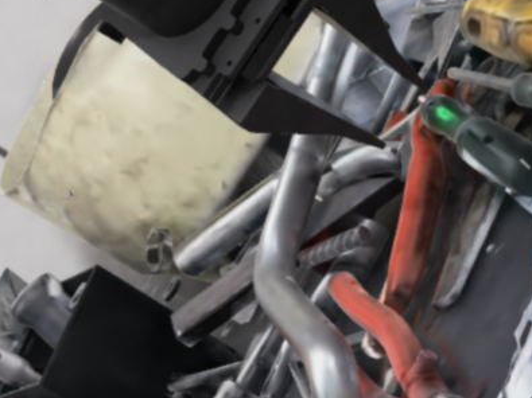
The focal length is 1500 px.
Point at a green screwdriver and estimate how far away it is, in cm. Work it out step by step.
Position in the image: (525, 179)
Endpoints: (471, 166), (496, 122)
Span in the image = sqrt((496 - 471)**2 + (166 - 122)**2) = 51 px
Physical span ~ 2.4 cm
Distance = focal length * physical span / span in the image = 1500 * 2.4 / 51 = 70.6 cm
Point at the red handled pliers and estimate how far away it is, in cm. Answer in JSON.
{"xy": [424, 397], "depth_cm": 61.4}
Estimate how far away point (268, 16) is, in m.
0.58
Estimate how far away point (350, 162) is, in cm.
81.6
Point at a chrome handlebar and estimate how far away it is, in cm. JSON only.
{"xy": [294, 198], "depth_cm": 80.5}
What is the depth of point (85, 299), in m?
0.86
